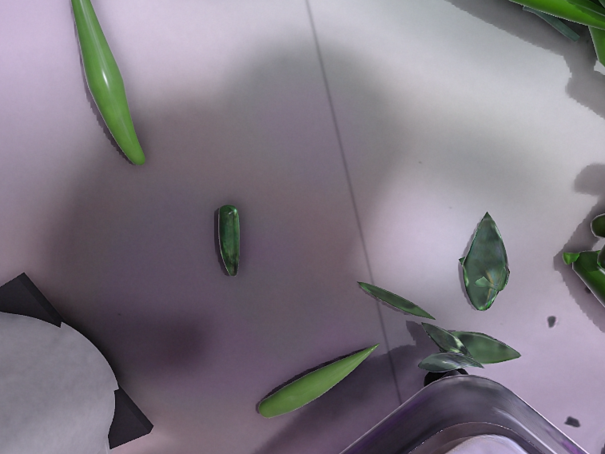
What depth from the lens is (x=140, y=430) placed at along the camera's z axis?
0.396 metres

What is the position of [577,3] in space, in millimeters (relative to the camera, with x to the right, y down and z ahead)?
(139, -113, 232)

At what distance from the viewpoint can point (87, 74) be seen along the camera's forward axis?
0.917 ft

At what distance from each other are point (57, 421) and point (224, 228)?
18.7cm

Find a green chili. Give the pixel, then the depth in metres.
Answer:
[98, 81], 0.278 metres

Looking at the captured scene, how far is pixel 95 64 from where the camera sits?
27.6 cm

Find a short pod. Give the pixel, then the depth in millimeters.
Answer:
(231, 240), 315 millimeters

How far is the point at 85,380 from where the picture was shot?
0.358 meters

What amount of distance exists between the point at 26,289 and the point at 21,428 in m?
0.102

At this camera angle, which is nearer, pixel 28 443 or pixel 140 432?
pixel 28 443

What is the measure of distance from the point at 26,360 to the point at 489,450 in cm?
31.7

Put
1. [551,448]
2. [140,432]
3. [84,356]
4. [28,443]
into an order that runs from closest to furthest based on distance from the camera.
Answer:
1. [551,448]
2. [28,443]
3. [84,356]
4. [140,432]

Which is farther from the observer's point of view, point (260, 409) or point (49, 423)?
point (260, 409)

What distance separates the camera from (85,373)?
1.181 feet

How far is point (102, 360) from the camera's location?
0.374m

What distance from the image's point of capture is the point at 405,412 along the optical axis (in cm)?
28.7

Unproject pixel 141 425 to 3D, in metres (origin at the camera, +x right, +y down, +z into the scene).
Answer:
(-0.138, 0.170, 0.393)

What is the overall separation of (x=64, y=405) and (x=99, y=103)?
0.220 m

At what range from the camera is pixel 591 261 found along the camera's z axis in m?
0.292
